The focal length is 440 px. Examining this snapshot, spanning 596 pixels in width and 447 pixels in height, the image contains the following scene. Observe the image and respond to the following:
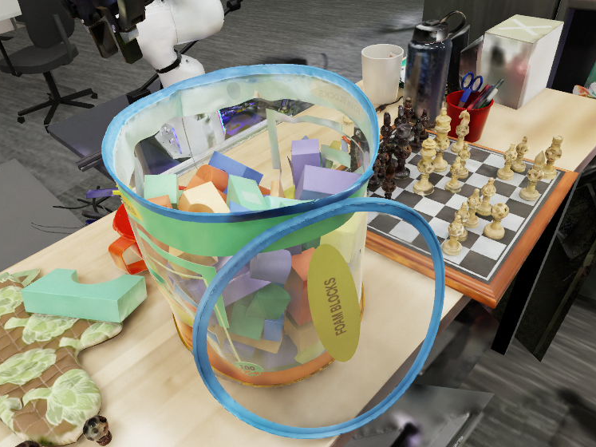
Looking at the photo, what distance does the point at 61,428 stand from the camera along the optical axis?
0.494 meters

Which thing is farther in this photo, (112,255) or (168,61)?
(168,61)

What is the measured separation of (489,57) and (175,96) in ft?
2.608

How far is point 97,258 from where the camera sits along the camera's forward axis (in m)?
0.748

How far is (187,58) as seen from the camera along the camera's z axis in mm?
1084

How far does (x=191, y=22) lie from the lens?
998mm

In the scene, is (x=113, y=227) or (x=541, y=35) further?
(x=541, y=35)

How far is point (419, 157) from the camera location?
2.869 ft

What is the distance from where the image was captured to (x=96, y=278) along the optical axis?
2.334 feet

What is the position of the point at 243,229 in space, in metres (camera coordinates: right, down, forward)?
(-0.045, 0.005, 0.366)

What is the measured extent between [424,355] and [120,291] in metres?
0.413

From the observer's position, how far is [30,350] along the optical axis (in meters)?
0.587

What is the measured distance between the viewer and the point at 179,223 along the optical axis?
14.37 inches

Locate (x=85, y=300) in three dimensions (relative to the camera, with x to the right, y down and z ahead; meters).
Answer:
(-0.291, 0.106, 0.602)

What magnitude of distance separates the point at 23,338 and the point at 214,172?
0.349 metres

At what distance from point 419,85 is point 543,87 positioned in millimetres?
388

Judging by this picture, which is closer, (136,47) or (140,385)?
(136,47)

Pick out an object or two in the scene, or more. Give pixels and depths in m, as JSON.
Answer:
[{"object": "green foam arch block", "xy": [53, 290], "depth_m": 0.619}, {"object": "tan king", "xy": [440, 164], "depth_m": 0.828}, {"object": "white cup", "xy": [377, 57], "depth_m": 1.110}]
